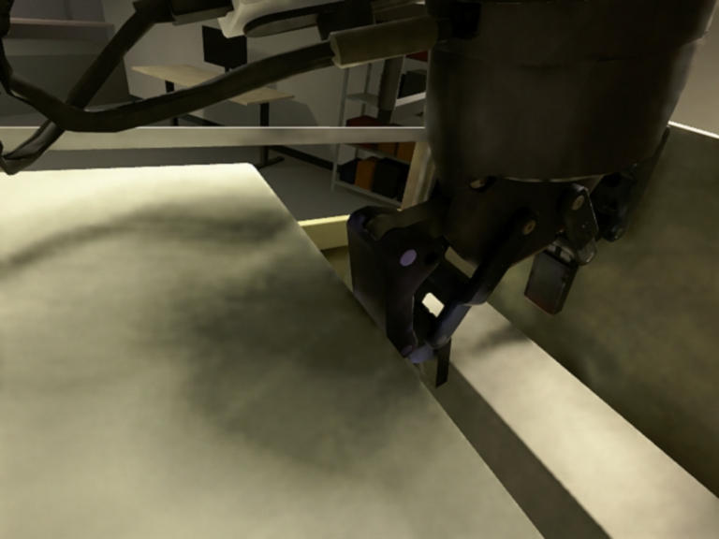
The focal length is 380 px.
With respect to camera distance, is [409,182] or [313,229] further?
[409,182]

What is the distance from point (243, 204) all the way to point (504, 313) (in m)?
0.200

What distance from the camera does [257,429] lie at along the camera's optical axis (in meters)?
0.096

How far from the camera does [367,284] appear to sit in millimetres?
138

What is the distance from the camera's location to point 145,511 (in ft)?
0.257

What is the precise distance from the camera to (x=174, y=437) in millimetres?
91

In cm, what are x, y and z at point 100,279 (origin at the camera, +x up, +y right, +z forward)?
(-0.3, -8.9, 13.2)

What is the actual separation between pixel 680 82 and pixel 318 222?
241 mm

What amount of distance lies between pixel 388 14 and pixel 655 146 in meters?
0.584

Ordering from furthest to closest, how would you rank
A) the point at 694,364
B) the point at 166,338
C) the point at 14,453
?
the point at 694,364, the point at 166,338, the point at 14,453

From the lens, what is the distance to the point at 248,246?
162mm

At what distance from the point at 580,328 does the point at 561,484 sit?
0.345 feet

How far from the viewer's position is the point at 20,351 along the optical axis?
0.104 meters

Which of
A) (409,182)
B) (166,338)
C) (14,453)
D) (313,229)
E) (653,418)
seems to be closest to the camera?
(14,453)

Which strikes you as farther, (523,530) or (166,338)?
(166,338)

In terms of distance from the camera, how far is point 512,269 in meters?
0.271

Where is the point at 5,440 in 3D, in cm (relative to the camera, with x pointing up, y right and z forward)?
(-3.8, -7.9, 8.5)

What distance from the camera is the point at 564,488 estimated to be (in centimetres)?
16.0

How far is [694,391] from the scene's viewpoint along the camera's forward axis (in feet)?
0.627

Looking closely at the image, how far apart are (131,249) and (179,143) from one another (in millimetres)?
98

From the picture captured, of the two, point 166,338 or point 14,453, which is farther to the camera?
point 166,338

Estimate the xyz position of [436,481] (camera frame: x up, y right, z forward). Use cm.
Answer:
(-5.1, 1.9, 9.2)

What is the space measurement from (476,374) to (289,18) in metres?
0.182
